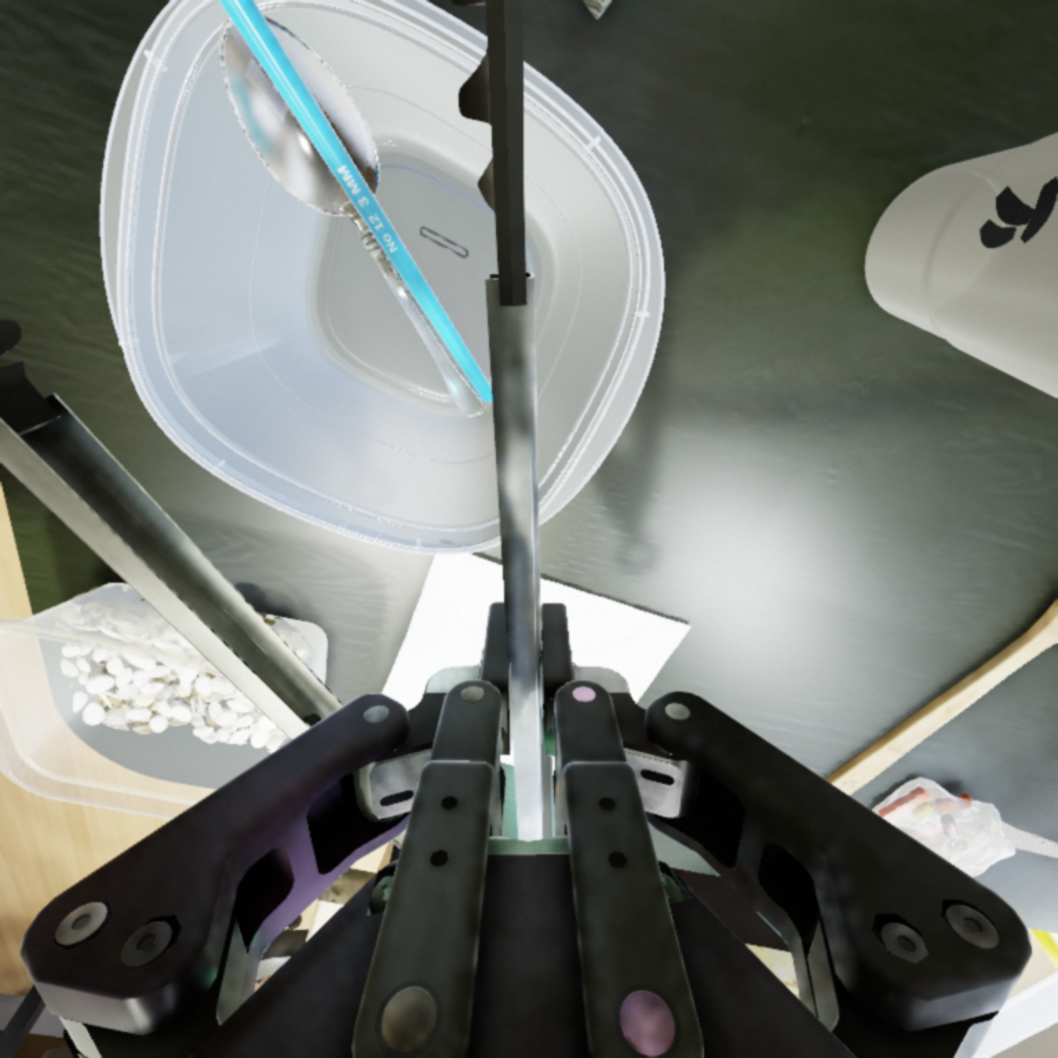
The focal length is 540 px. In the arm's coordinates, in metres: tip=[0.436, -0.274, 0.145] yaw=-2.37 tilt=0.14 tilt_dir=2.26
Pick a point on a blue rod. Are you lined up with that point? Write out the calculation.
Blue rod: pixel (272, 54)
Spot straight below the gripper: (530, 519)
Offset right in the picture ≈ -0.066 m
Offset up in the picture ≈ 0.140 m
Picture right, in the arm's axes = (cos(yaw), sin(yaw)) = (cos(-2.37), sin(-2.37)) = (-0.717, -0.697)
Picture up, in the arm's axes = (-sin(yaw), cos(yaw)) = (0.697, -0.717)
Move = offset right · picture right + offset up · picture up = -0.066 · (-0.717, -0.697) + 0.140 · (0.697, -0.717) = (0.145, -0.054) m
Goal = tip + move = (0.436, -0.274) + (0.145, -0.054) = (0.581, -0.328) m
Distance to move = √(0.145² + (-0.054)²) = 0.155 m
Lined up (within 0.02 m)? 0.155 ≥ 0.02, so no
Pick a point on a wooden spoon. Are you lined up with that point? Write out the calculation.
Wooden spoon: pixel (1006, 657)
Spot straight below the gripper: (530, 519)
Offset right in the picture ≈ 0.303 m
Offset up in the picture ≈ -0.139 m
Picture right, in the arm's axes = (cos(yaw), sin(yaw)) = (cos(-2.37), sin(-2.37)) = (-0.717, -0.697)
Picture up, in the arm's axes = (-sin(yaw), cos(yaw)) = (0.697, -0.717)
Move = offset right · picture right + offset up · picture up = 0.303 · (-0.717, -0.697) + (-0.139) · (0.697, -0.717) = (-0.314, -0.112) m
Goal = tip + move = (0.436, -0.274) + (-0.314, -0.112) = (0.122, -0.386) m
Distance to move = √((-0.314)² + (-0.112)²) = 0.333 m
Lined up (within 0.02 m)? 0.333 ≥ 0.02, so no
